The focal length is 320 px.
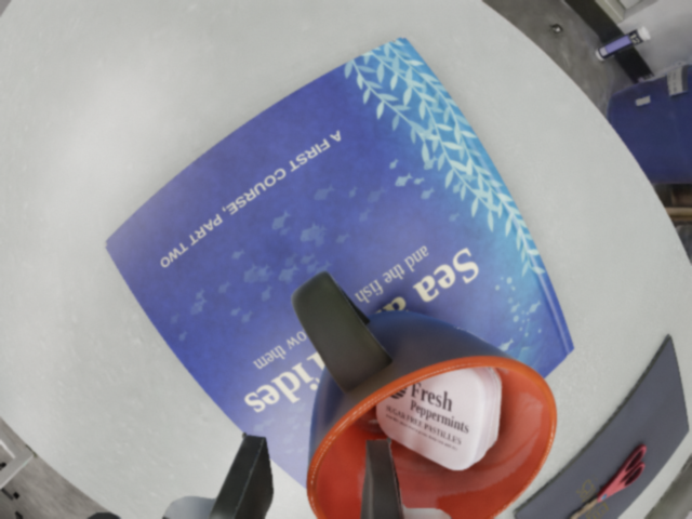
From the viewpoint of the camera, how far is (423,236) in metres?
0.159

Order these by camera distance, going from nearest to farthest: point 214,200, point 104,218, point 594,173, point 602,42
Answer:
point 214,200 → point 104,218 → point 594,173 → point 602,42

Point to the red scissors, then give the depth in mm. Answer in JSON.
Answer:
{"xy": [616, 479], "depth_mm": 227}

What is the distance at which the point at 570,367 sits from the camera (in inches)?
8.71

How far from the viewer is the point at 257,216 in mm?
150

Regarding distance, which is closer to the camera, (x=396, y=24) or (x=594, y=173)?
(x=396, y=24)

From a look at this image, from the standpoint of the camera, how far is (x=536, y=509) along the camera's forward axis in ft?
0.773

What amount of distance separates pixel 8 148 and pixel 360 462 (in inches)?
14.38

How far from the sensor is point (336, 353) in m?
0.085

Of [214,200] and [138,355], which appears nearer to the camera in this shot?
[214,200]

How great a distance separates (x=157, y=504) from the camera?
0.654 feet

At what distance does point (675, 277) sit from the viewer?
0.233 m

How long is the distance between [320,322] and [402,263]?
0.081m

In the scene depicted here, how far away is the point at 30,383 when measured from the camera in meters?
0.175

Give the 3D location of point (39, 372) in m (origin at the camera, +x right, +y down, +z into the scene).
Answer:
(-0.277, 0.102, 0.176)

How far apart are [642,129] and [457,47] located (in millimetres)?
1337

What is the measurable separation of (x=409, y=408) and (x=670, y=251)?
1.217 ft

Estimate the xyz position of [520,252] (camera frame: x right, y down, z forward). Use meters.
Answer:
(0.102, -0.004, 0.166)
